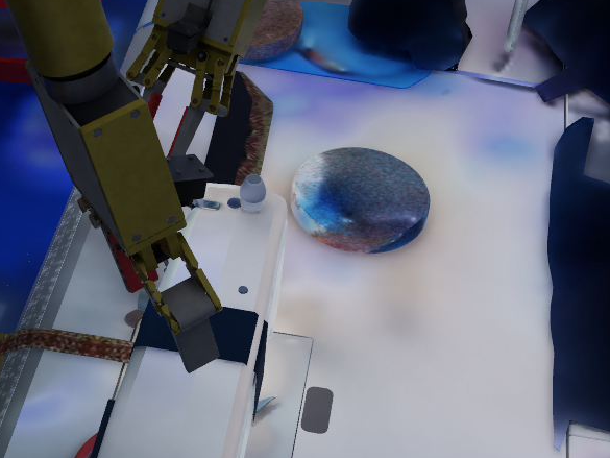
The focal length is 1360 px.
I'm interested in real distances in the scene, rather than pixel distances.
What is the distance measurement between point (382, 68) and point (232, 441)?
80.7 cm

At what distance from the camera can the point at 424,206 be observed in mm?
1477

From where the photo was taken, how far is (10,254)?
7.970ft

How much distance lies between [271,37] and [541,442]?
2.111 ft

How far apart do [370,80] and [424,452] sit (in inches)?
22.07

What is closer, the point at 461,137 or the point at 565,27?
the point at 461,137

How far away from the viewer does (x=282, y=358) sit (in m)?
1.328

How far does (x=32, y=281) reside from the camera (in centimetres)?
238.7

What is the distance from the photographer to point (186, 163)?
843 millimetres

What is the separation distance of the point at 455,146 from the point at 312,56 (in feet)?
0.740

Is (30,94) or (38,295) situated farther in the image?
(30,94)

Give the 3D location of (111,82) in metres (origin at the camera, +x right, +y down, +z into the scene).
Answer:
(-0.108, -0.082, 0.758)

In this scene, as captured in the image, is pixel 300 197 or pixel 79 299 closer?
pixel 79 299

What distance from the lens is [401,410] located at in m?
1.295

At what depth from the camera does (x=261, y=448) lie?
124.6cm

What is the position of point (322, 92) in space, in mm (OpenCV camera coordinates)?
(21, -165, 1642)

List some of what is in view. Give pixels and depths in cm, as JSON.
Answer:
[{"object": "brown woven strap", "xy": [97, 350], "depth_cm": 130.9}]

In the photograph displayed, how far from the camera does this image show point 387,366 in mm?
1333
